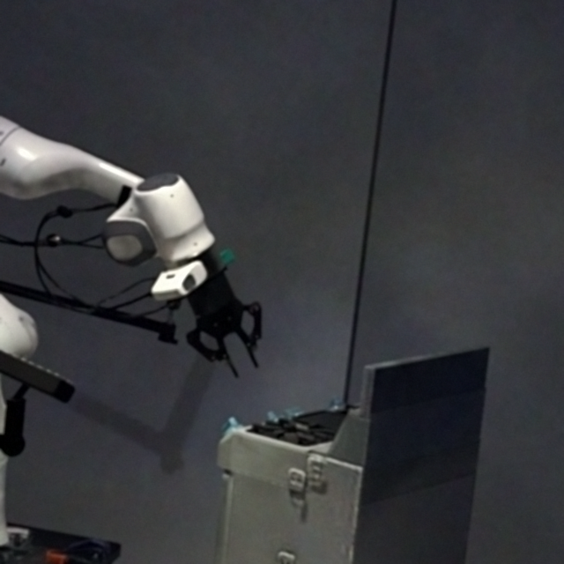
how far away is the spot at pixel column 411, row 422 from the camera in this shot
3.21 meters
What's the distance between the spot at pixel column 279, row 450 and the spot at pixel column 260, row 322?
0.25 meters
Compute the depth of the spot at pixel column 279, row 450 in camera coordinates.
3.20 meters
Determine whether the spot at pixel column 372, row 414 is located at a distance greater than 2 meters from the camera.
Yes
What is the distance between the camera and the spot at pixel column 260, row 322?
3.34 meters
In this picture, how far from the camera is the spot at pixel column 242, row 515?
3.25 meters
